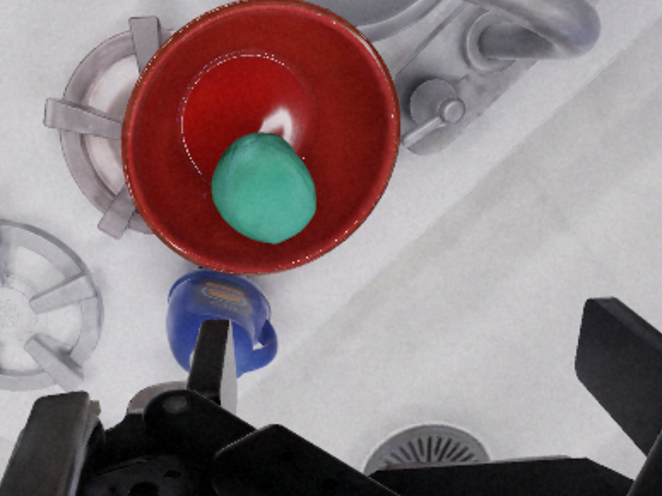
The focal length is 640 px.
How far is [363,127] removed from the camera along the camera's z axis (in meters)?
0.403

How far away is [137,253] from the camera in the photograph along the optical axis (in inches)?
17.70

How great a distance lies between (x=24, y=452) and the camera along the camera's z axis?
9.0 cm

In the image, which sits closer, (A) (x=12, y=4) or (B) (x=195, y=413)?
(B) (x=195, y=413)

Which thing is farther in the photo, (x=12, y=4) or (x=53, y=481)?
(x=12, y=4)

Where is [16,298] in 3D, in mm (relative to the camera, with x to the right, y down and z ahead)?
(-224, 36, 433)

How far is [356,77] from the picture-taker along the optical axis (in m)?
0.384

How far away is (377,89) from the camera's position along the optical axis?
37.7cm

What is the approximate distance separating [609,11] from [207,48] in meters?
0.258

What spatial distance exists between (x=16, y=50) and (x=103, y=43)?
58mm

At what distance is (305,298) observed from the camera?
18.76 inches

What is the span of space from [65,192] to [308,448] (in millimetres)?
390

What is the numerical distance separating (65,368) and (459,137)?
321 mm

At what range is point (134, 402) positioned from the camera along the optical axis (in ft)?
0.396

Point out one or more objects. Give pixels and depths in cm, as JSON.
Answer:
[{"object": "green ball", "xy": [242, 178], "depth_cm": 36.5}]

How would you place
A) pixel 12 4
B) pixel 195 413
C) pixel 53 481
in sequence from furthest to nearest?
pixel 12 4
pixel 195 413
pixel 53 481

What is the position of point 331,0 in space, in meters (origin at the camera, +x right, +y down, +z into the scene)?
(-0.003, -0.163, 0.459)

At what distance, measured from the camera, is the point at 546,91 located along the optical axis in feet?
1.495
